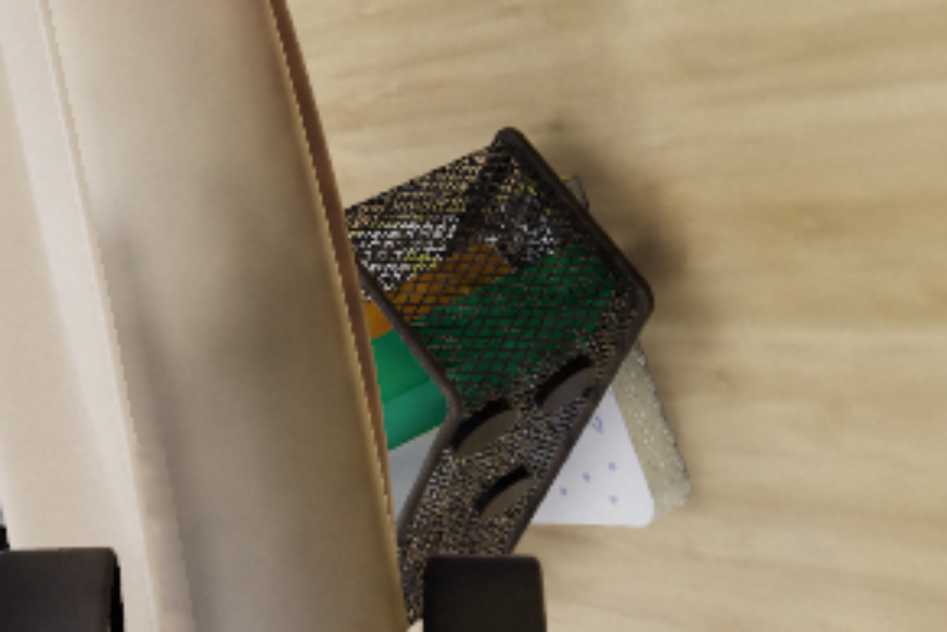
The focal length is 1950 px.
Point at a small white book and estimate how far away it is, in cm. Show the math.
Location: (649, 483)
Edge pixels: (585, 430), (689, 491)
Size in pixels = sqrt((689 - 585)^2 + (491 - 430)^2) = 121 px
Actual size ≈ 3.0 cm
Distance from the camera = focal length * actual size / size in pixels = 1950 * 3.0 / 121 = 48.3 cm
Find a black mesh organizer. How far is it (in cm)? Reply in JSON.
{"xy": [499, 503], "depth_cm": 49.3}
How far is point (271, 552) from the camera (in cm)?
10.3
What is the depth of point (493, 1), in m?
0.493
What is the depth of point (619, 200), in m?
0.476
